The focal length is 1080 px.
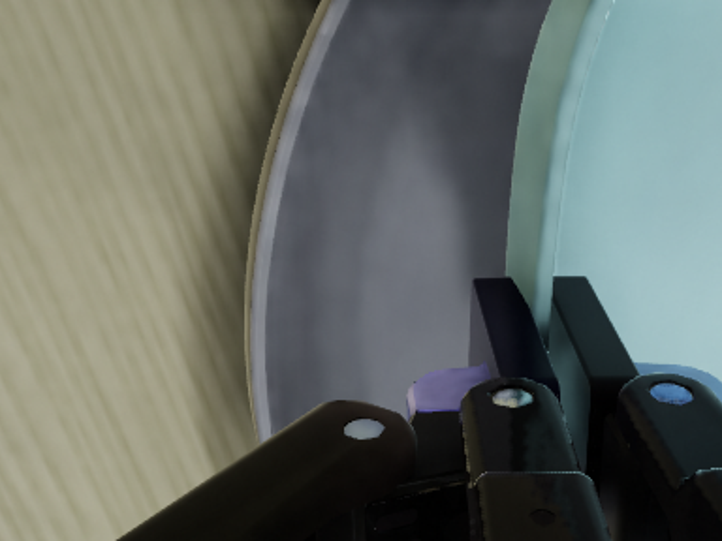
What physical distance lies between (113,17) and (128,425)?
0.259 feet

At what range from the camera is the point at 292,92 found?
18.5 cm

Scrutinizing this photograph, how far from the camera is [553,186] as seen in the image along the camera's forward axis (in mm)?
148

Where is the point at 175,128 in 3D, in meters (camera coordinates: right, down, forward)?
(-0.034, -0.026, 0.196)

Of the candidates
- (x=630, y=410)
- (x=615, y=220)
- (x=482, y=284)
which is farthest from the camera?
(x=615, y=220)

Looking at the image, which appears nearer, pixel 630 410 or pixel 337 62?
pixel 630 410

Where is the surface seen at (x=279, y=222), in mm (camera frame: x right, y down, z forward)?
(-15, -9, 197)

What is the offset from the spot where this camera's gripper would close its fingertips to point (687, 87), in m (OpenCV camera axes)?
(0.029, -0.042, 0.012)

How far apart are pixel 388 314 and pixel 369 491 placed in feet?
0.359

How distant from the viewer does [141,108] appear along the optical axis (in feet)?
0.631

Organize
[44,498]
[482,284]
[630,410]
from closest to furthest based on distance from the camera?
1. [630,410]
2. [482,284]
3. [44,498]

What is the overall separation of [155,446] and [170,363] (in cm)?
1.8

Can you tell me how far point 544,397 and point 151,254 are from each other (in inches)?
3.89

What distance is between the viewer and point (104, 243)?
0.198 meters

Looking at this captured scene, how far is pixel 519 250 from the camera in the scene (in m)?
0.161

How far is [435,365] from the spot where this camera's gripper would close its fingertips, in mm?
60

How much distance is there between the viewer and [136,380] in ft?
0.687

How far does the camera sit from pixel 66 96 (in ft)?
0.612

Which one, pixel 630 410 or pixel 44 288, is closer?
pixel 630 410

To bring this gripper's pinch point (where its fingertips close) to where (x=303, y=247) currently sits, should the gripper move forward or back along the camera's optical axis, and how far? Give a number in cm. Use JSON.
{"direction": "forward", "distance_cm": 3.3}

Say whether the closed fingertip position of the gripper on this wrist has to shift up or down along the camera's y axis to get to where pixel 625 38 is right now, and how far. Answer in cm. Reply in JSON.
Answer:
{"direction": "up", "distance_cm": 4.9}

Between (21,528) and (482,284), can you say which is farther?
(21,528)

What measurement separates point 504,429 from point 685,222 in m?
0.090

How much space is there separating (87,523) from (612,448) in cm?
12.2

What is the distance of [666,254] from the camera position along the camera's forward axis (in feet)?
0.641

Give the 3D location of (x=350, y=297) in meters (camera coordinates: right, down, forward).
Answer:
(-0.002, 0.006, 0.218)

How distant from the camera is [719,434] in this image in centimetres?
11.8
